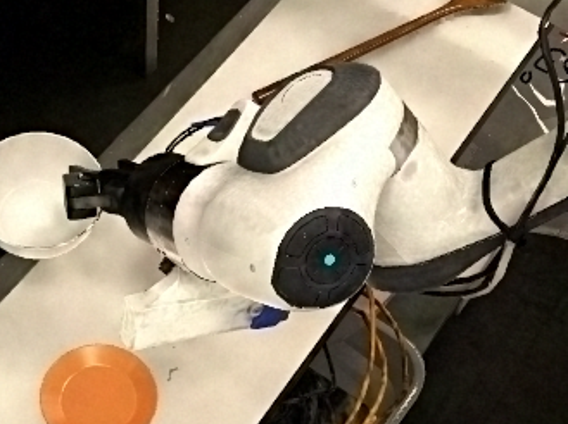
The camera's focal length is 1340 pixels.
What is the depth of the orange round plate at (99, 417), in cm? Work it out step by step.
Physical size ~ 10.3 cm
Opposite edges: (39, 398), (158, 398)
Size in the image = 158 - 39 = 119 px
Distance = focal length * physical size / size in the image = 1340 * 10.3 / 119 = 116.0 cm
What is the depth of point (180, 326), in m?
1.01
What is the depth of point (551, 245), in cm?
227.3
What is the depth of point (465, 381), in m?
2.14
